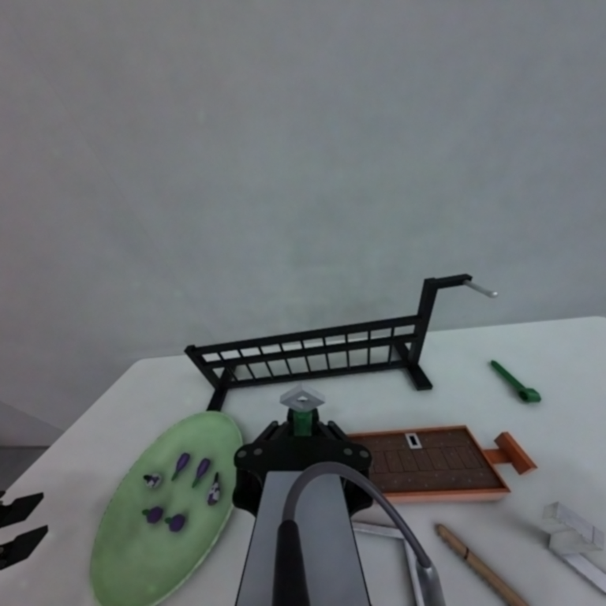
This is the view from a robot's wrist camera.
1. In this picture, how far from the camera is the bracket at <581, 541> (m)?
Approximately 0.154 m.
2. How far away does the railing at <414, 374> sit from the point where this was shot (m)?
0.340 m or so.
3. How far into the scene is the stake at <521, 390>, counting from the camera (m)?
Around 0.287 m.
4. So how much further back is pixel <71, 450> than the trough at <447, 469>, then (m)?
0.142 m.
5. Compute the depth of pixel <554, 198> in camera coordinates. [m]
I'd estimate 0.274 m.
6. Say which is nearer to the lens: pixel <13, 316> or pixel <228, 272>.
Closer: pixel <228, 272>
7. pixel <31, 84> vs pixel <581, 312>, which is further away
It's pixel <581, 312>.
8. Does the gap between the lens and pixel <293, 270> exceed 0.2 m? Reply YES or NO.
YES
